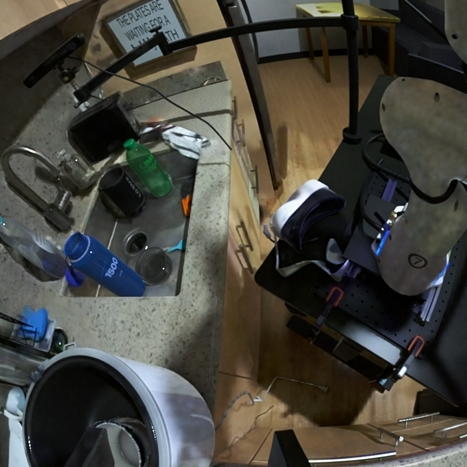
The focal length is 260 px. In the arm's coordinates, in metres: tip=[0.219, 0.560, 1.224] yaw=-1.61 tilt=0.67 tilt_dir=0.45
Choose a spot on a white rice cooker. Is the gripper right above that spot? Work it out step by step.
White rice cooker: at (179, 412)
Where the gripper would land: (287, 392)
Gap right in the image ≈ -0.103 m
Gap up in the image ≈ -0.005 m
Image right, in the arm's axes = (cos(yaw), sin(yaw)) = (cos(-1.61), sin(-1.61)) = (-0.039, -0.999)
Image up, in the arm's axes = (-sin(yaw), cos(yaw)) = (0.999, -0.039)
Move = gap right * image right + gap up * image up = -0.103 * (-0.039, -0.999) + (-0.005) * (0.999, -0.039) = (-0.001, 0.103) m
Target = tip + move = (0.219, 0.560) + (-0.001, 0.103) = (0.218, 0.663) m
Length of the move = sqrt((-0.001)^2 + 0.103^2) = 0.103 m
Lined up (within 0.02 m)? 0.103 >= 0.02, so no
